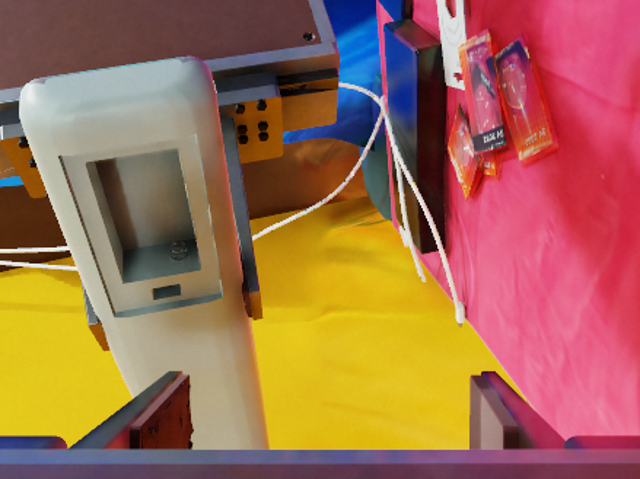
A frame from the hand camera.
distance between the white cable at (458,305) and the grey remote at (153,157) (centimetres) ... 38.7
distance to the red battery pack at (522,80) minus distance to the grey remote at (153,157) (centimetres) ... 17.4
depth excess of the spot at pixel (315,312) over the white cable at (458,305) (centimetres) ... 10.5
camera depth of the spot at pixel (282,360) (centimetres) ... 61.4
farther of the spot at pixel (489,447) and the spot at pixel (101,108) ... spot at pixel (101,108)
distance from camera to the spot at pixel (80,430) (centimetres) ... 57.1
